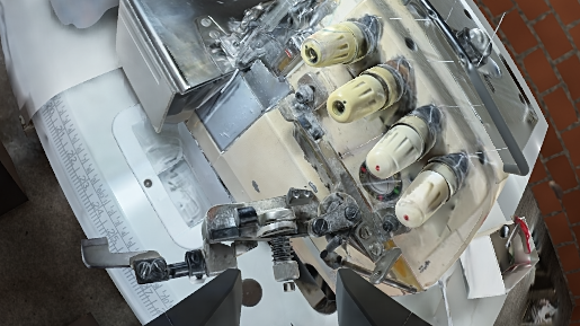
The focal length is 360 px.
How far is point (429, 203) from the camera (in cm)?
15.3
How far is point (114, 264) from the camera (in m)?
0.167
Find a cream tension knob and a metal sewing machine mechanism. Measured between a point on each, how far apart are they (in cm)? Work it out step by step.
Cream tension knob: pixel (313, 53), depth ≈ 16.1 cm
Metal sewing machine mechanism: pixel (211, 261), depth ≈ 17.6 cm
Offset across the image ≈ 11.3 cm
Depth offset = 17.6 − 16.1 = 1.5 cm
Distance = √(offset across the image² + depth offset²) = √(11.3² + 1.5²) = 11.4 cm
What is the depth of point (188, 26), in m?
0.229
